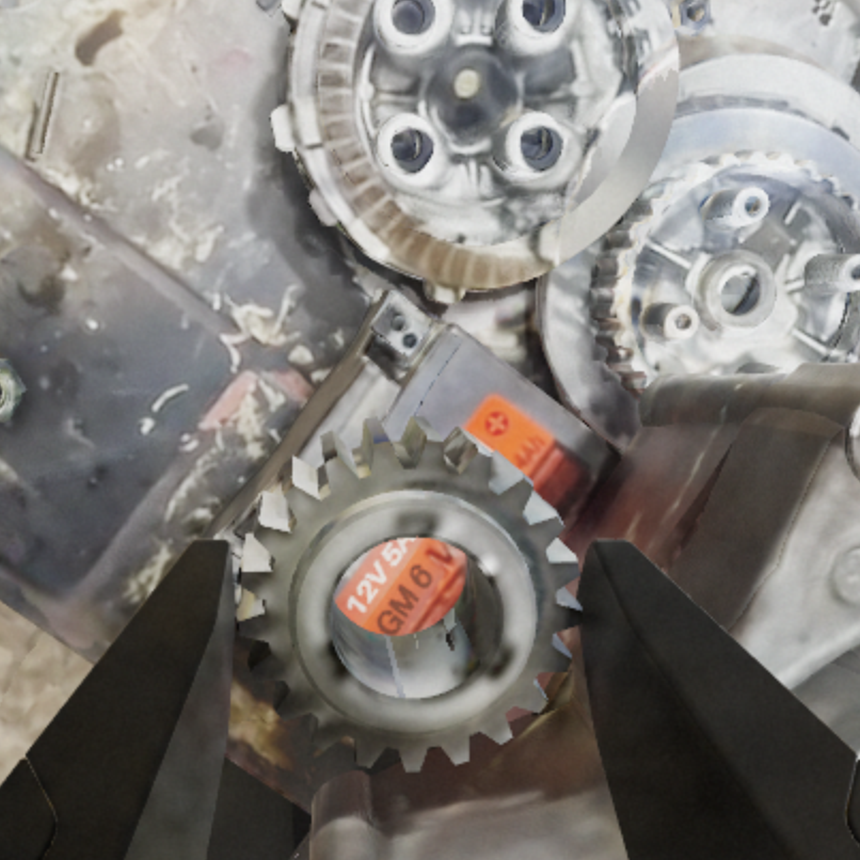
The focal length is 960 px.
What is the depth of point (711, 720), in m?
0.078
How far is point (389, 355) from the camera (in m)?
0.275
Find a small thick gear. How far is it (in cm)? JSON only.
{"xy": [404, 476], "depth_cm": 10.1}
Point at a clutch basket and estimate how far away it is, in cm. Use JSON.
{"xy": [515, 141], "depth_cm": 27.7}
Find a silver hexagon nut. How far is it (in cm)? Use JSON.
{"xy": [13, 385], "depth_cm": 31.3}
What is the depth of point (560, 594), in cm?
10.9
